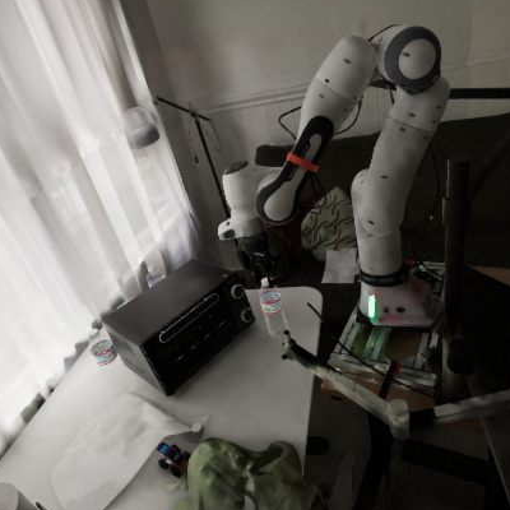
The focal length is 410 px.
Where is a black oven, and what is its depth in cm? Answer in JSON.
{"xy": [202, 314], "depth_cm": 114.5}
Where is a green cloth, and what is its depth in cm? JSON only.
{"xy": [272, 505], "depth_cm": 78.3}
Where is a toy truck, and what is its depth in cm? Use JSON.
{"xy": [168, 453], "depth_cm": 91.8}
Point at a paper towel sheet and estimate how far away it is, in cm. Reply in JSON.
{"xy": [88, 481], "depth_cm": 94.4}
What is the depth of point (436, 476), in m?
1.519
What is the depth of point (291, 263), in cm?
214.7
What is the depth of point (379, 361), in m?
1.031
